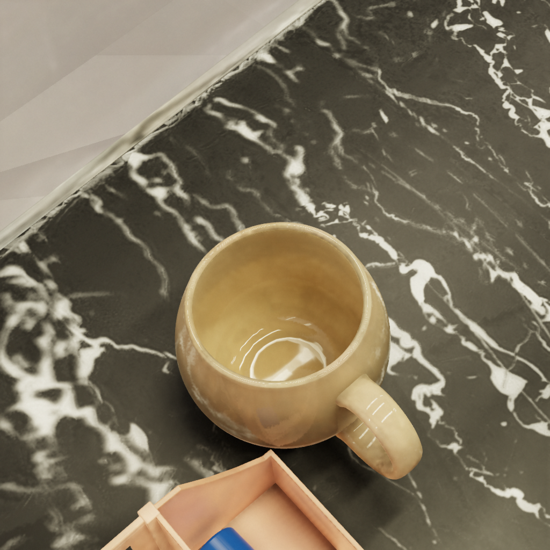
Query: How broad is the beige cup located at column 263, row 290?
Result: 9.8cm
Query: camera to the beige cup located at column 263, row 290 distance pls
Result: 56.7cm
